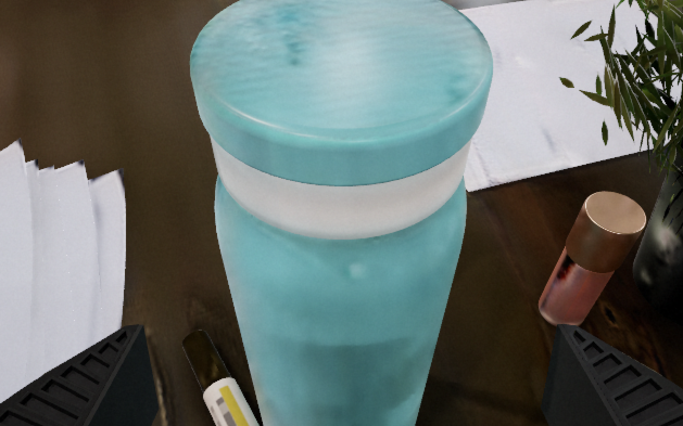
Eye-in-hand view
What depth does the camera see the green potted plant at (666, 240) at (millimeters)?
Approx. 276 mm.
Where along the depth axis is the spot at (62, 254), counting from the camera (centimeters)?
Approx. 31.5 cm.
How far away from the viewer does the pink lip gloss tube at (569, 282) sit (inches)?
Approx. 10.7 in.
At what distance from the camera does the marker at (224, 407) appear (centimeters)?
Approx. 24.8 cm.
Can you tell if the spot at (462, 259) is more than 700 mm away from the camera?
Nope.
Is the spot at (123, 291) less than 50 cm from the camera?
Yep.
